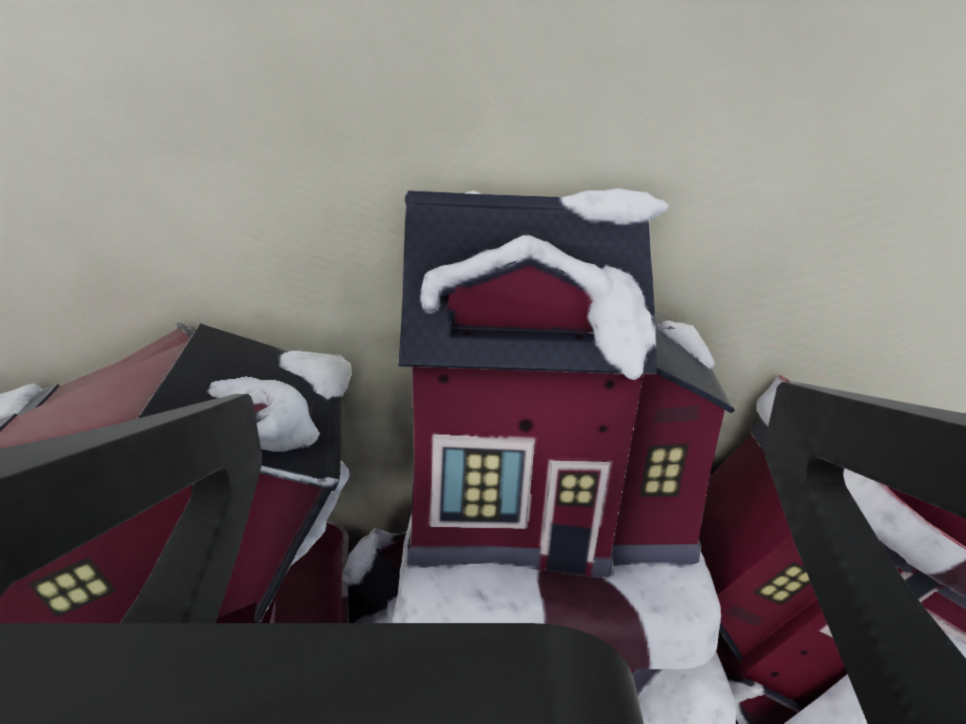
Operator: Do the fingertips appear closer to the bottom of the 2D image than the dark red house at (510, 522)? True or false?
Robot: False
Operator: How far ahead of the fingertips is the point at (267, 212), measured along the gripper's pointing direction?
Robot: 9.5 cm
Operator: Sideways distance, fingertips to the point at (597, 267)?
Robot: Right 2.2 cm
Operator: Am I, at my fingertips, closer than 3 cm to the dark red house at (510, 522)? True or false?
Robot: False
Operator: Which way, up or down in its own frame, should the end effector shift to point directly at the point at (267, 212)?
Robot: Up
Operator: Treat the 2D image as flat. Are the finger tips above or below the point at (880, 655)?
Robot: Above
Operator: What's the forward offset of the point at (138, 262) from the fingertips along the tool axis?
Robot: 9.5 cm
